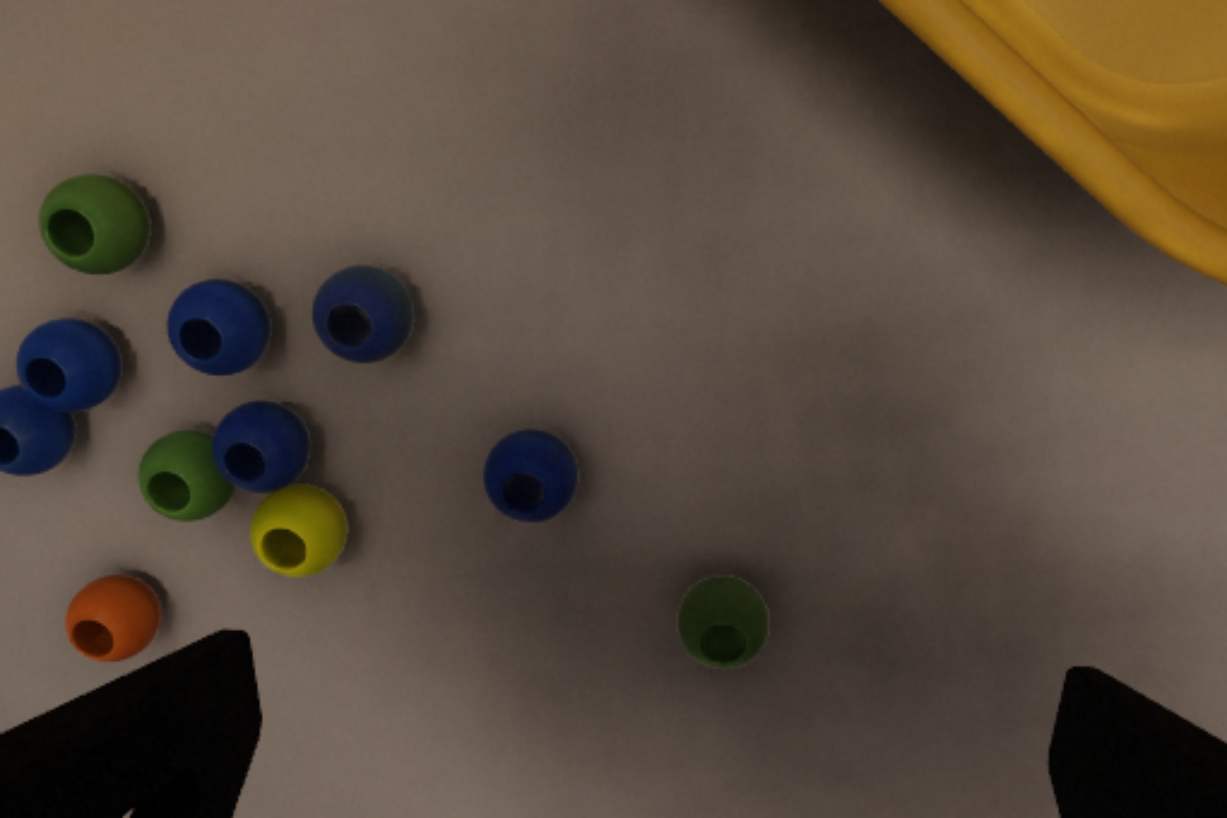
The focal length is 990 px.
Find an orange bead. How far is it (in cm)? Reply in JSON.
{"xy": [97, 617], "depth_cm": 20.8}
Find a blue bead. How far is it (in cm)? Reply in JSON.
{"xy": [552, 472], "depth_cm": 18.9}
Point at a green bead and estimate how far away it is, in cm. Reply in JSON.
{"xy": [188, 494], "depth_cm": 20.5}
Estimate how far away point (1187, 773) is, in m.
0.082
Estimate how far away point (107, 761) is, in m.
0.082
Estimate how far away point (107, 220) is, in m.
0.181
